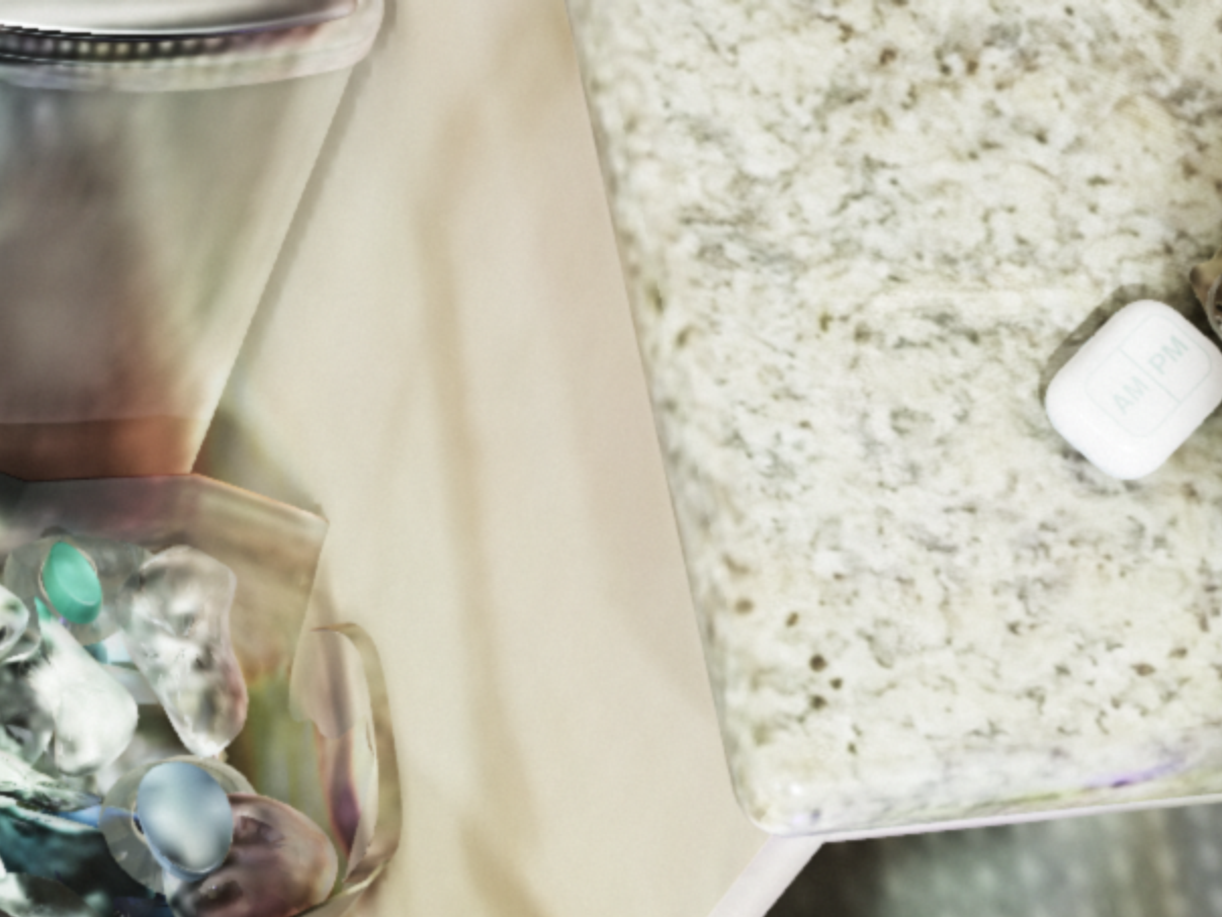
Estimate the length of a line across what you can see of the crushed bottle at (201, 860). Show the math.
Actual size ≈ 6.5 cm
Opposite edges: (166, 897), (264, 795)
Size in pixels = sqrt((264 - 166)^2 + (897 - 795)^2) = 141 px
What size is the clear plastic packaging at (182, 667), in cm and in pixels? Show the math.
Actual size ≈ 9.8 cm
Opposite edges: (171, 548), (191, 752)
Size in pixels = sqrt((191 - 171)^2 + (752 - 548)^2) = 205 px
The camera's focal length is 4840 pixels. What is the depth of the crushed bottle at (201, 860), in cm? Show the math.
Depth = focal length * actual size / size in pixels = 4840 * 6.5 / 141 = 223.1 cm
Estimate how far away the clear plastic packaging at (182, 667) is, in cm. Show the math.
Depth = focal length * actual size / size in pixels = 4840 * 9.8 / 205 = 231.4 cm
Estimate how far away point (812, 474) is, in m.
1.560
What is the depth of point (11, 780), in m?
2.123
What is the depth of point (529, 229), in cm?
181.4
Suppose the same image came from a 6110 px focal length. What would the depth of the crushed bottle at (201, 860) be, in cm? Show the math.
Depth = focal length * actual size / size in pixels = 6110 * 6.5 / 141 = 281.7 cm
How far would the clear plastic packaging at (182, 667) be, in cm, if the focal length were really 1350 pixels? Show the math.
Depth = focal length * actual size / size in pixels = 1350 * 9.8 / 205 = 64.5 cm
